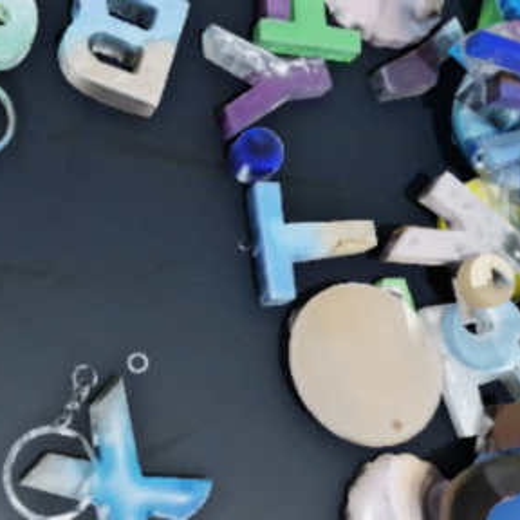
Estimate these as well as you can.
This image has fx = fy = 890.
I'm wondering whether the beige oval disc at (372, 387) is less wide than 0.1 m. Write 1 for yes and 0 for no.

1

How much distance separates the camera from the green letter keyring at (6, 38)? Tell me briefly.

The green letter keyring at (6, 38) is at a depth of 0.299 m.

